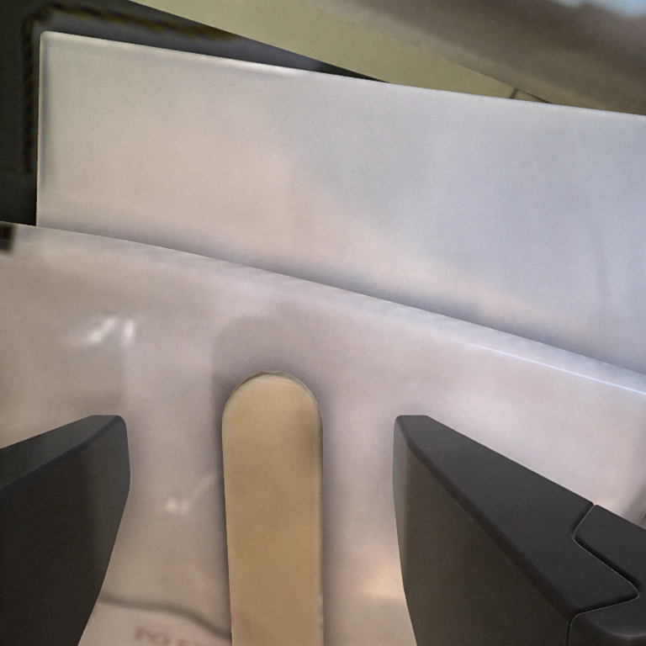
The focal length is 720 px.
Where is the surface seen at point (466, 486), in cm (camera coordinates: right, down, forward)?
(1.2, 1.4, 6.2)

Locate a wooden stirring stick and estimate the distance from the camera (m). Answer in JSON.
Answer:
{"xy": [258, 559], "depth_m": 0.104}

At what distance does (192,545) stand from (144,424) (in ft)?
0.07

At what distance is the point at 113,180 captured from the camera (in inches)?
4.34

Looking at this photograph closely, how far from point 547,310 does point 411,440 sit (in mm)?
48

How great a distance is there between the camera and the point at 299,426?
0.10m

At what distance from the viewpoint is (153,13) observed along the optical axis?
10.6cm

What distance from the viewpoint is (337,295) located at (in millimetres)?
108

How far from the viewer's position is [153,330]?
0.351ft

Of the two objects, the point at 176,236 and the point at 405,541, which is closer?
the point at 405,541

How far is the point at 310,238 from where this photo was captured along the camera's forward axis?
0.369 ft

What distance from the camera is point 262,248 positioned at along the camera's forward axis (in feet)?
0.37

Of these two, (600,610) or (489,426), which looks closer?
(600,610)

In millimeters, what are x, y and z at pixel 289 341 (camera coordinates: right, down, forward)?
(-5, 3, 108)

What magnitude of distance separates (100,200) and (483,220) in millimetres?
60

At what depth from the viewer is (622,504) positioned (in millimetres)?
115

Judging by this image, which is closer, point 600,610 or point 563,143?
point 600,610
